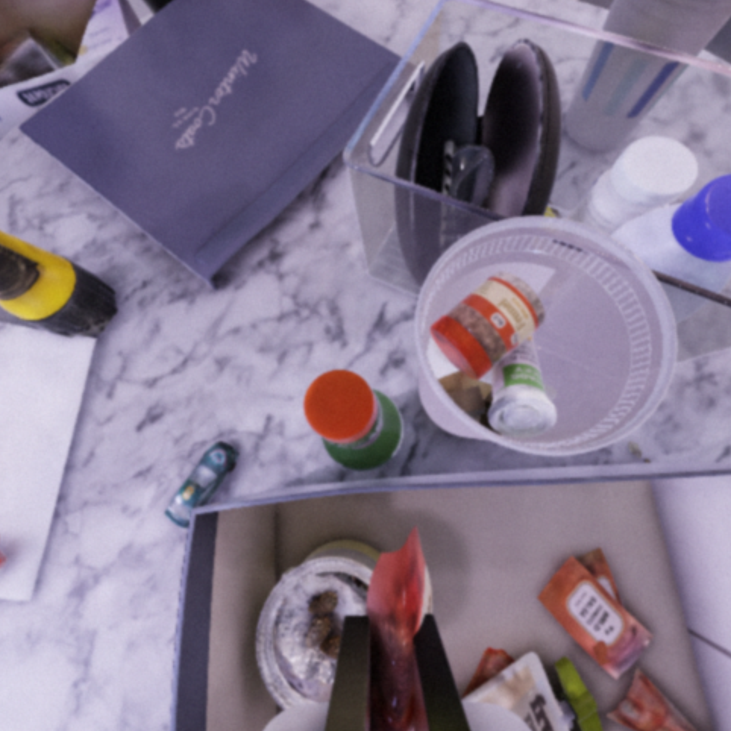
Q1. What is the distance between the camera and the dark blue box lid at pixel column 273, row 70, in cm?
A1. about 36.9 cm

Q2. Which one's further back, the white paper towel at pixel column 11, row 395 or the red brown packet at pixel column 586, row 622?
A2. the white paper towel

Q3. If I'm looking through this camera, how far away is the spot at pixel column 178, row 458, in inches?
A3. about 11.1 in

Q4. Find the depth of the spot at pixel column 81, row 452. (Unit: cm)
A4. about 29.0 cm

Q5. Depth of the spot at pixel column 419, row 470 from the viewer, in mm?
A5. about 261 mm

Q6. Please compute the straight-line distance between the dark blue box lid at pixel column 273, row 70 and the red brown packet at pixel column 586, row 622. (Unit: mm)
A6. about 575 mm

